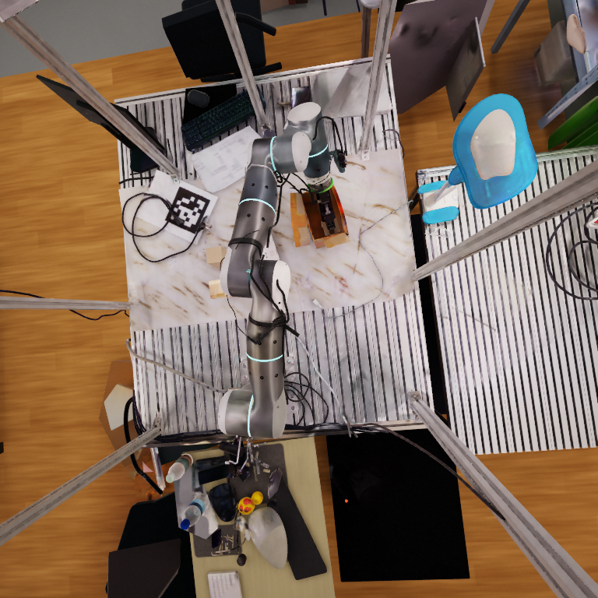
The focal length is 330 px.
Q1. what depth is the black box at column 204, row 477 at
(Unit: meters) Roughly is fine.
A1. Roughly 1.3 m

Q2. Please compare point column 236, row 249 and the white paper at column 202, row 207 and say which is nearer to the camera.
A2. Point column 236, row 249

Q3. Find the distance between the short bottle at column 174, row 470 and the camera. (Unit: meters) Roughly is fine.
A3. Roughly 1.3 m

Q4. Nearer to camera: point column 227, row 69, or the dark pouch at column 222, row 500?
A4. The dark pouch at column 222, row 500

